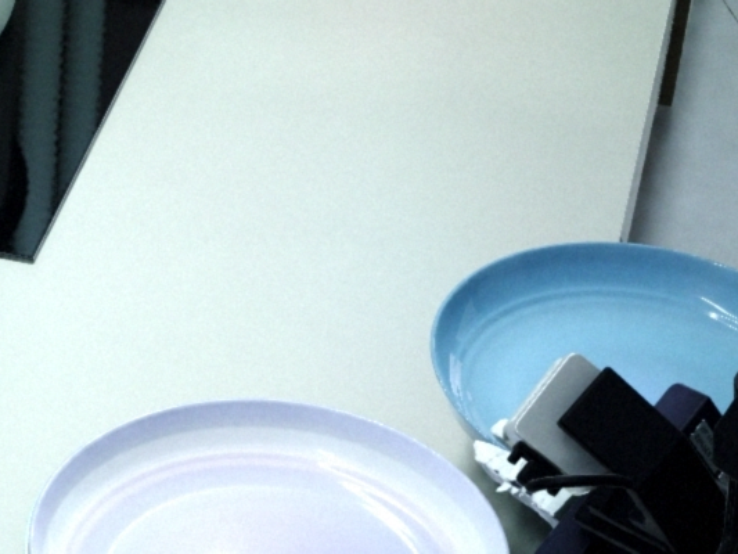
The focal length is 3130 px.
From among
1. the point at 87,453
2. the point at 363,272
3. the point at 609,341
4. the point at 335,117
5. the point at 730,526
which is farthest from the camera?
the point at 335,117

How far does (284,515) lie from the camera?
1317 millimetres

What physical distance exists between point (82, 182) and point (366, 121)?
0.166 meters

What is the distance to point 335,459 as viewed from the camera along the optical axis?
1344 mm

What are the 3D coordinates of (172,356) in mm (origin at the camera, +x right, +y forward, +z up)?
(-91, 1447, -37)

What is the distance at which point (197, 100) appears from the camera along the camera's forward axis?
5.394 feet

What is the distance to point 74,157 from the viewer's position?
1.577m

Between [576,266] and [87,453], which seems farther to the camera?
[576,266]

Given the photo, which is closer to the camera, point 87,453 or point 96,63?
point 87,453

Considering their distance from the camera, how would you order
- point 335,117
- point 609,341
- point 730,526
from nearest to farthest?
1. point 730,526
2. point 609,341
3. point 335,117

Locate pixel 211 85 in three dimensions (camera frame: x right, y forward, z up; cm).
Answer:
(-8.4, 165.9, 10.2)

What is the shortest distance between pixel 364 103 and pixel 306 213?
4.68 inches

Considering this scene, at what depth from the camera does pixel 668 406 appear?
1.247 meters

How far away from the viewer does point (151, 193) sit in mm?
1563

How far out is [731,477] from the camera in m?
1.128

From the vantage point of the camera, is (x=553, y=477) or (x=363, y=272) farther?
(x=363, y=272)

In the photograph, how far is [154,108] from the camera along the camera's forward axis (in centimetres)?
163.2

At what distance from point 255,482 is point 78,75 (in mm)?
380

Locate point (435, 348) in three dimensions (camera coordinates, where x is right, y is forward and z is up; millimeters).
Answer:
(29, 1364, -31)

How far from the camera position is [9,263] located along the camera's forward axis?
1.497m

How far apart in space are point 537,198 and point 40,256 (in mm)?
263

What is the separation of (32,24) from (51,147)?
127mm

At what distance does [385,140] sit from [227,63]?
0.108 meters
